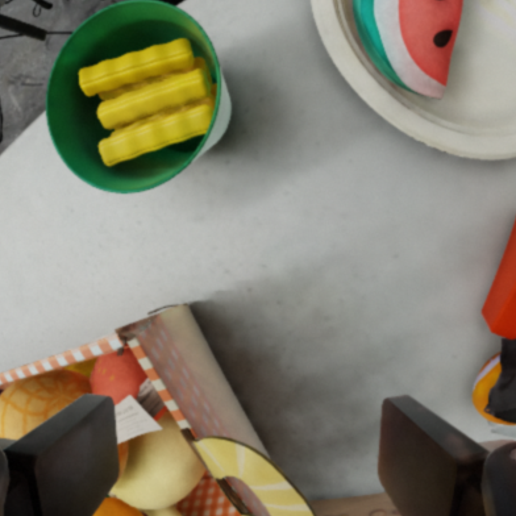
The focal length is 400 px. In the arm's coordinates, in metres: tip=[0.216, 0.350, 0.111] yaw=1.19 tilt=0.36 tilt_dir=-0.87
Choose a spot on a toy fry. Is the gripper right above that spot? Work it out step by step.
Toy fry: at (183, 127)
Going straight down, the gripper lands at: (294, 262)
Gap right in the image: about -0.044 m
Gap up in the image: about 0.075 m
Image right, in the arm's axes = (cos(yaw), sin(yaw)) = (cos(1.19), sin(1.19)) = (0.372, 0.928)
Image up, in the arm's axes = (-sin(yaw), cos(yaw)) = (-0.928, 0.372)
Move = gap right * image right + gap up * image up = -0.044 * (0.372, 0.928) + 0.075 * (-0.928, 0.372) = (-0.086, -0.013) m
Goal = tip + move = (0.216, 0.350) + (-0.086, -0.013) = (0.130, 0.337) m
Distance to move = sqrt((-0.086)^2 + (-0.013)^2) = 0.087 m
Lined up (within 0.02 m)? 0.087 >= 0.02, so no
